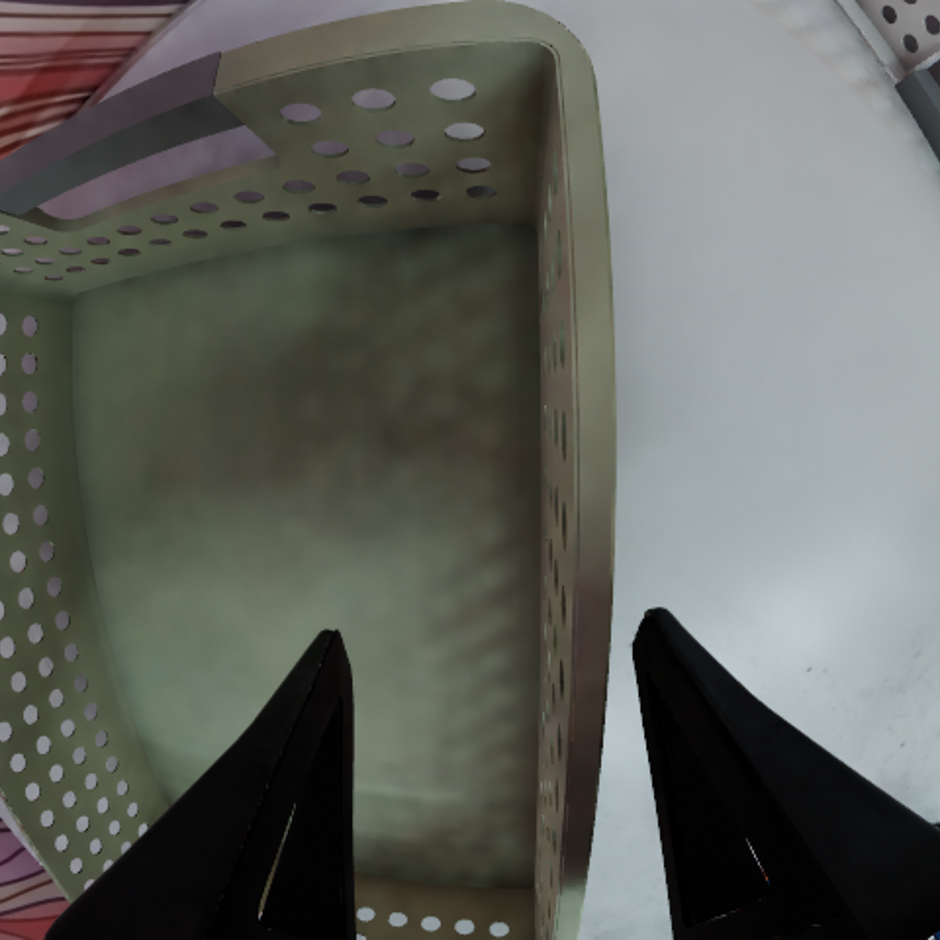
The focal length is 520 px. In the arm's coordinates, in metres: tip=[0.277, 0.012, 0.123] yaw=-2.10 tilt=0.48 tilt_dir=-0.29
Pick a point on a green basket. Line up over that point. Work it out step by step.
Green basket: at (204, 373)
Going straight down, the gripper lands at: (511, 556)
Offset right in the image ≈ -0.101 m
Offset up in the image ≈ 0.065 m
Image right, in the arm's axes = (cos(yaw), sin(yaw)) = (cos(-2.10), sin(-2.10)) = (-0.505, -0.863)
Image up, in the arm's axes = (-sin(yaw), cos(yaw)) = (0.863, -0.505)
Move = offset right * image right + offset up * image up = -0.101 * (-0.505, -0.863) + 0.065 * (0.863, -0.505) = (0.107, 0.054) m
Goal = tip + move = (0.277, 0.012) + (0.107, 0.054) = (0.384, 0.066) m
Length of the move = sqrt(0.107^2 + 0.054^2) = 0.120 m
Lined up before the move (within 0.02 m)? 0.120 >= 0.02, so no
